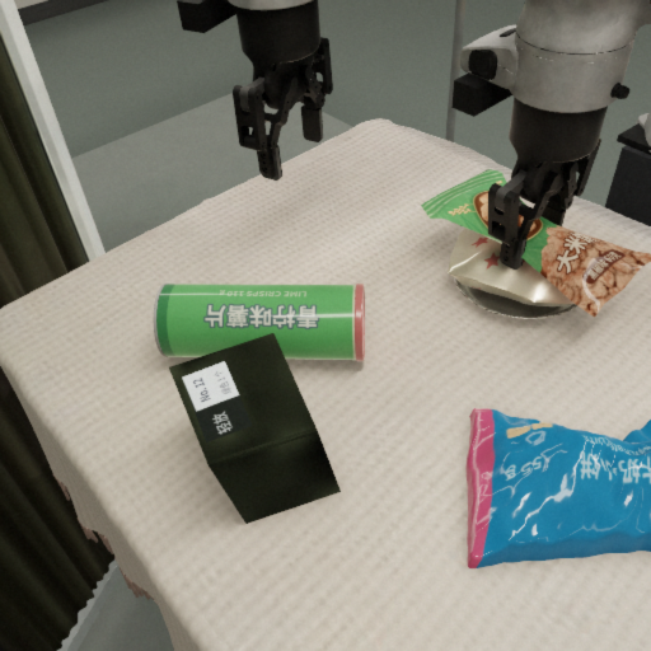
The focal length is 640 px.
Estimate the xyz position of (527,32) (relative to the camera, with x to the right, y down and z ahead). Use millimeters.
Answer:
(152, -221, 480)

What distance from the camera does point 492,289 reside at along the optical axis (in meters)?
0.642

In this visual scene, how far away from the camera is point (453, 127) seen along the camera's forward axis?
4.827 feet

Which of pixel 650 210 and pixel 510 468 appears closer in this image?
pixel 510 468

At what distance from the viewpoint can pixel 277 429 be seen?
1.484ft

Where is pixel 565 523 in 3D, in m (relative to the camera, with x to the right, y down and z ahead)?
(0.171, 0.141, 0.454)

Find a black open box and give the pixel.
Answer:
[237, 403]

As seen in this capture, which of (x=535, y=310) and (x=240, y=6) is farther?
(x=535, y=310)

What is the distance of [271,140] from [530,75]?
0.245 m

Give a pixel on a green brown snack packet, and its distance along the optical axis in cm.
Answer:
(604,266), 58.4 cm

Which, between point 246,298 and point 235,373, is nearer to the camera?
point 235,373

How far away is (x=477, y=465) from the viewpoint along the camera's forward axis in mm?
508

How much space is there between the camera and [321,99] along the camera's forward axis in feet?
2.213

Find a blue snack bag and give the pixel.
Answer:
(532, 516)

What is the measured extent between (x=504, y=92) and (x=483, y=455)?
0.318 meters

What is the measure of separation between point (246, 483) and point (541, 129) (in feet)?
1.196

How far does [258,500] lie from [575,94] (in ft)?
1.281

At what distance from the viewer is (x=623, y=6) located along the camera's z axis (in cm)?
44.7

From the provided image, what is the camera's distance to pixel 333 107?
2470mm

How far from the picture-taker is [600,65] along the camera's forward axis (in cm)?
46.9
